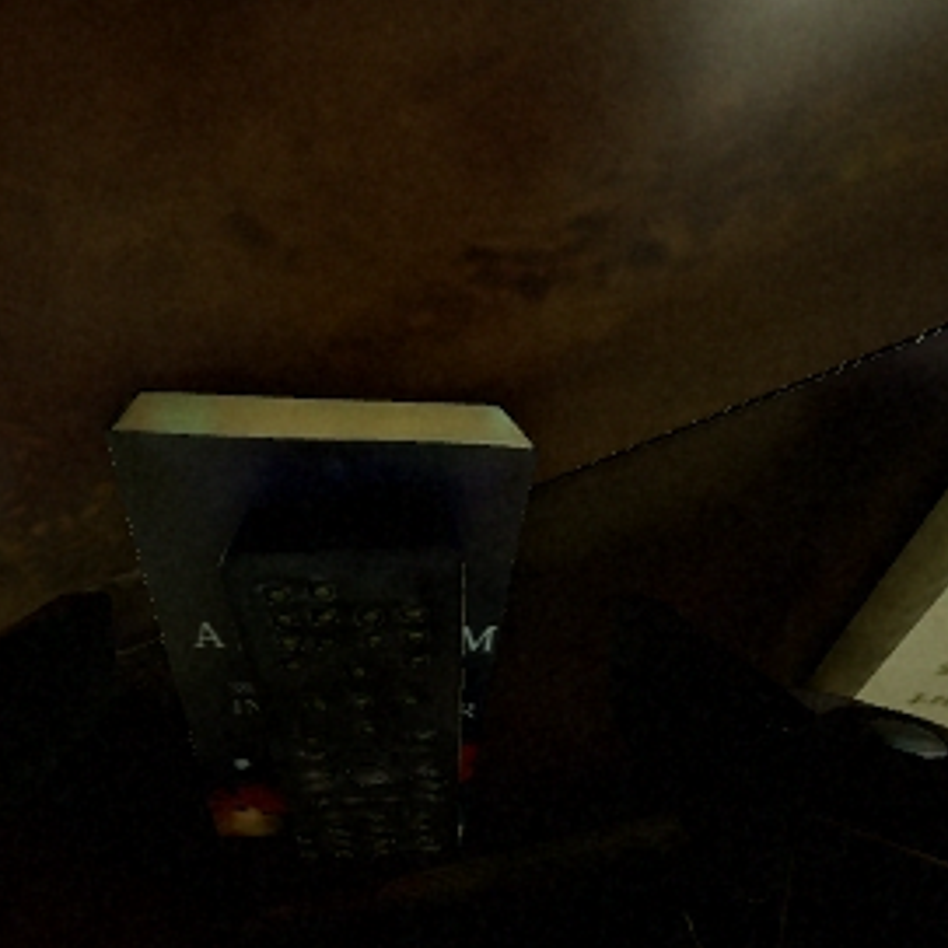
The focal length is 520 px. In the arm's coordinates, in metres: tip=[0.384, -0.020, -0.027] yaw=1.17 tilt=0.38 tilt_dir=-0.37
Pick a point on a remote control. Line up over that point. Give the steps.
Remote control: at (341, 757)
Spot straight below the gripper: (374, 561)
Error right in the image: about -0.013 m
Error up in the image: about -0.073 m
Image right, in the arm's axes = (cos(yaw), sin(yaw)) = (cos(1.17), sin(1.17)) = (0.390, 0.921)
Image up, in the arm's axes = (-sin(yaw), cos(yaw)) = (-0.921, 0.390)
Move = error right * image right + error up * image up = -0.013 * (0.390, 0.921) + (-0.073) * (-0.921, 0.390) = (0.062, -0.040) m
New position = tip + move = (0.384, -0.020) + (0.062, -0.040) = (0.446, -0.060) m
Length of the move = sqrt(0.062^2 + (-0.040)^2) = 0.074 m
Lined up before moving (within 0.02 m)? 0.074 >= 0.02, so no
